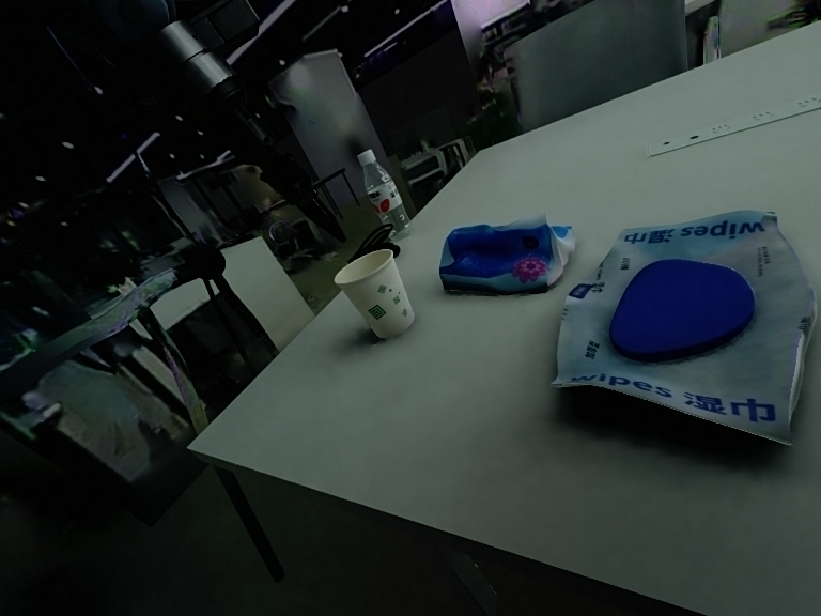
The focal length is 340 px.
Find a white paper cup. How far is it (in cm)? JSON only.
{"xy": [384, 311], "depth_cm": 37.4}
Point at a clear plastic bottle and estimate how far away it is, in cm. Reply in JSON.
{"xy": [382, 197], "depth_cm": 66.6}
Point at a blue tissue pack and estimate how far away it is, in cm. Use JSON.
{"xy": [482, 249], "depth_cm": 41.4}
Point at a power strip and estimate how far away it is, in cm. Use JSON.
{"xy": [785, 113], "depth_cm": 43.5}
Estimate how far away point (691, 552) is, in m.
0.14
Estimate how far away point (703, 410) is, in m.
0.17
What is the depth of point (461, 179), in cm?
94.8
